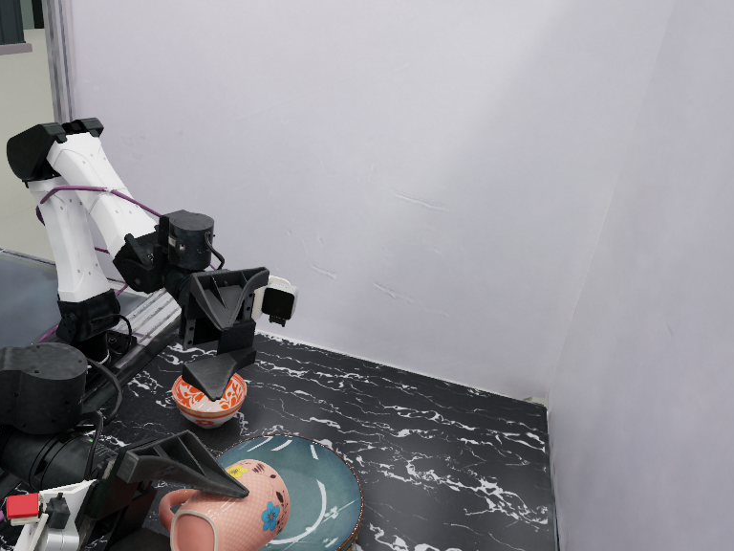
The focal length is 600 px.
Pixel (294, 510) from pixel (273, 22), distance (centimetres)?
=> 78.4 centimetres
How much farther into the scene does pixel (294, 510) lie than pixel (732, 517) (centimetres)?
=> 33.8 centimetres
Hey, which is nearer the camera, pixel (488, 481) or pixel (458, 231)?
=> Pixel (488, 481)
Estimate the camera's range to pixel (470, 261). (in centimetres)
=> 109.5 centimetres
Give me the depth of pixel (411, 309). (in centimetres)
=> 116.1 centimetres
Give me the depth of pixel (273, 22). (in centimetres)
=> 101.7 centimetres
